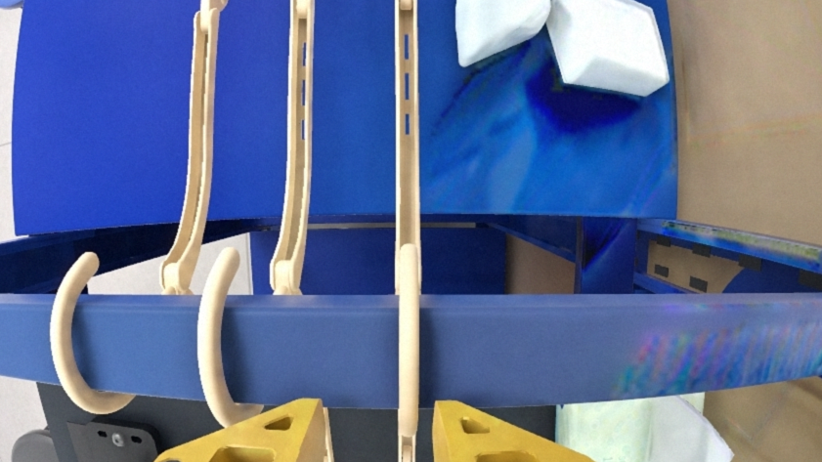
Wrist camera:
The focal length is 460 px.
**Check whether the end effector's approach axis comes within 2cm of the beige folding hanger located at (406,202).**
yes

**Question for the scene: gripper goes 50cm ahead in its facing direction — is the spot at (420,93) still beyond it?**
no

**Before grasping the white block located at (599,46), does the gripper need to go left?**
no

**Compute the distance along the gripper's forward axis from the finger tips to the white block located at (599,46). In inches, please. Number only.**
7.8

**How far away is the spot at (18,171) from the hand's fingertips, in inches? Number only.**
14.5

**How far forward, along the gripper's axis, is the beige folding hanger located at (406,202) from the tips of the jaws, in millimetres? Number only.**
106

